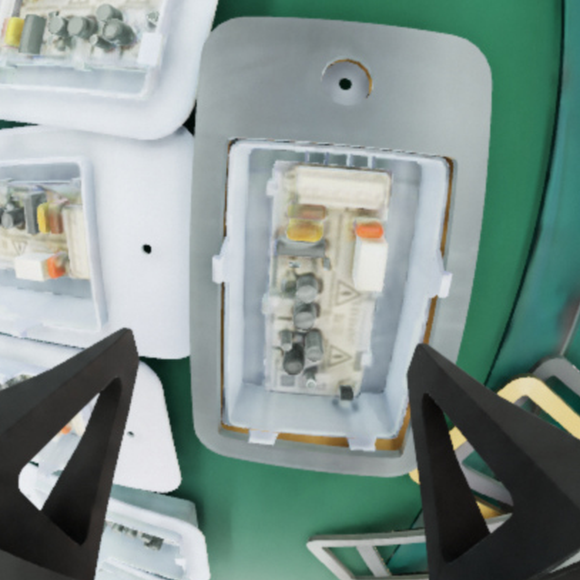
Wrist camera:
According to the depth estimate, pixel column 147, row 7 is 0.12m from the camera.
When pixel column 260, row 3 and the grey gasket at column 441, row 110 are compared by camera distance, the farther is pixel column 260, row 3.
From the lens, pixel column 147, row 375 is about 0.17m away.
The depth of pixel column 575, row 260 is 0.16m.
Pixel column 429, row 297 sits 0.13m from the camera.
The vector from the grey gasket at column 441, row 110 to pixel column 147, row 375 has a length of 0.16m.
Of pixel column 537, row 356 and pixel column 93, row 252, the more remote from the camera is pixel column 537, row 356.
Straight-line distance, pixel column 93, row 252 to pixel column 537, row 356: 0.22m.
